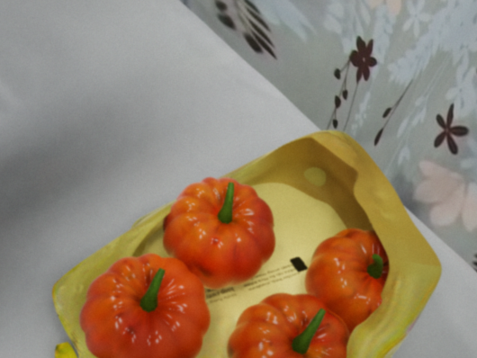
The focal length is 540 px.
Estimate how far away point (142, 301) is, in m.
0.343
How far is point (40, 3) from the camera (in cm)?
57.7
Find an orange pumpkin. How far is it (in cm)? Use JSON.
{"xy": [225, 211], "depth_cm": 39.1}
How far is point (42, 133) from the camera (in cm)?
47.8
